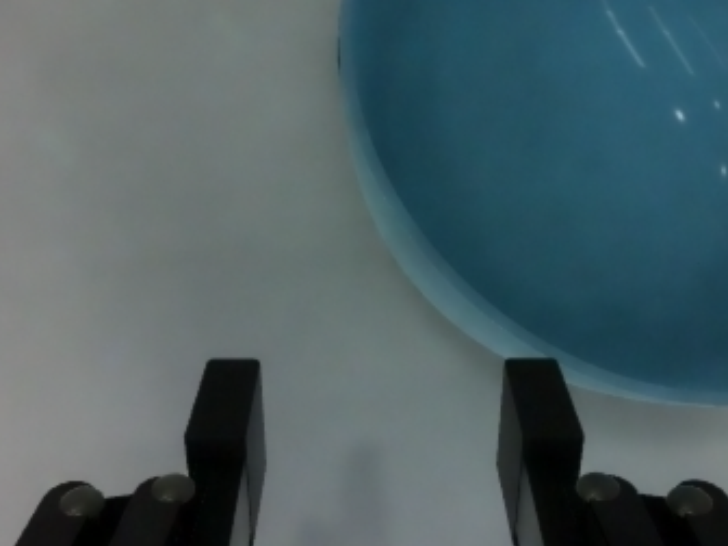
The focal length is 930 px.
Checking the blue bowl seen at [551, 63] against pixel [293, 479], the one with less depth is pixel [293, 479].
The camera sees pixel [20, 87] at a depth of 25.3 cm.
Pixel [245, 115] has a depth from the camera of 26.3 cm.
Measured from the camera, pixel [315, 122] is 26.6 cm away.
From the viewpoint of this photo, pixel [217, 107] is 26.2 cm away.
The range from the camera to pixel [655, 536] is 10.2 cm.
Between pixel [315, 122] and the blue bowl seen at [551, 63], the distance is 7.4 cm.
